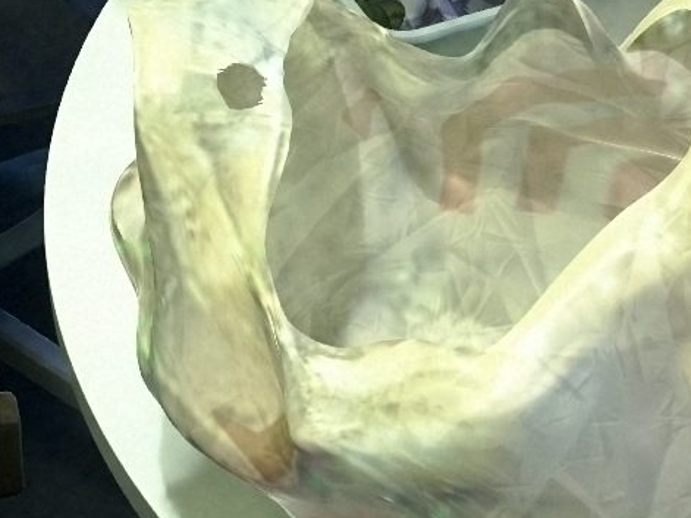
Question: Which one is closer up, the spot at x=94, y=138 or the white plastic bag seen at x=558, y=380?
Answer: the white plastic bag seen at x=558, y=380

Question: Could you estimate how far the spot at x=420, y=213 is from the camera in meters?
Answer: 1.68 m

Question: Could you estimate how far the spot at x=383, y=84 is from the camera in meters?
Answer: 1.60 m

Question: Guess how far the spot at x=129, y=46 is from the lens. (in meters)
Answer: 1.88 m

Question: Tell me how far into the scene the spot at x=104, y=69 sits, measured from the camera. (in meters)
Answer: 1.86 m

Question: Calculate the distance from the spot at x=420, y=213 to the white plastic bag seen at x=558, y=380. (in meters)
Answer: 0.30 m

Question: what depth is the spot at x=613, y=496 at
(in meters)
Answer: 1.42 m

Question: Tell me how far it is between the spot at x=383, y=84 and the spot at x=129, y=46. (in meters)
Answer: 0.31 m

